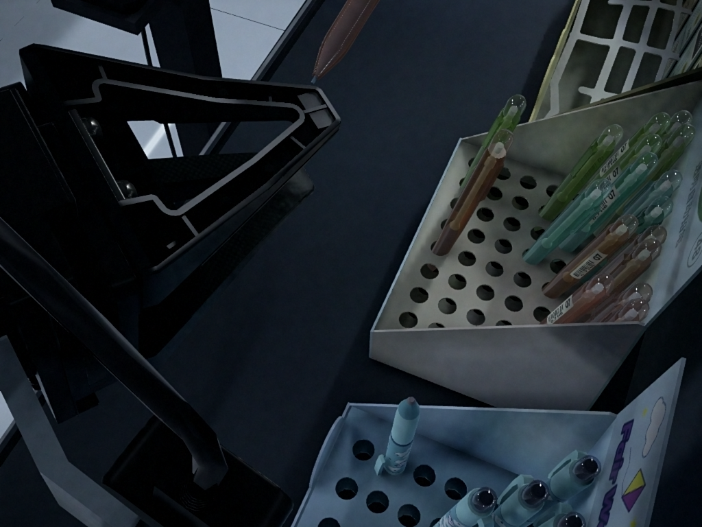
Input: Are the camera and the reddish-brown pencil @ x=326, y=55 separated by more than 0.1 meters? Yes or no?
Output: yes
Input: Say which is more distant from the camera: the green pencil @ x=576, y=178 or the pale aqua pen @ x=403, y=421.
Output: Depth comparison of the green pencil @ x=576, y=178 and the pale aqua pen @ x=403, y=421: the farther is the green pencil.
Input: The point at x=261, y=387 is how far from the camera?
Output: From the lens, the point at x=261, y=387 is about 0.472 meters away.
